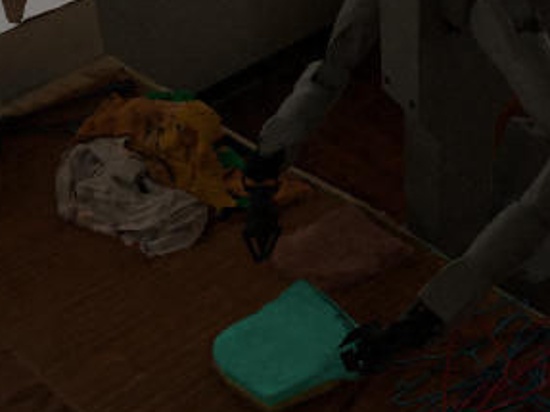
> The spot at x=215, y=361 or the white shirt near x=106, y=171, which one's closer?
spot at x=215, y=361
> Estimate the camera's range to the spot at x=119, y=108. Report lengths in cm. A rough figure will do. Number only.
361
> Report the depth value at the spot at x=142, y=144. Report lengths in cm. A rough figure will do. Number only.
349
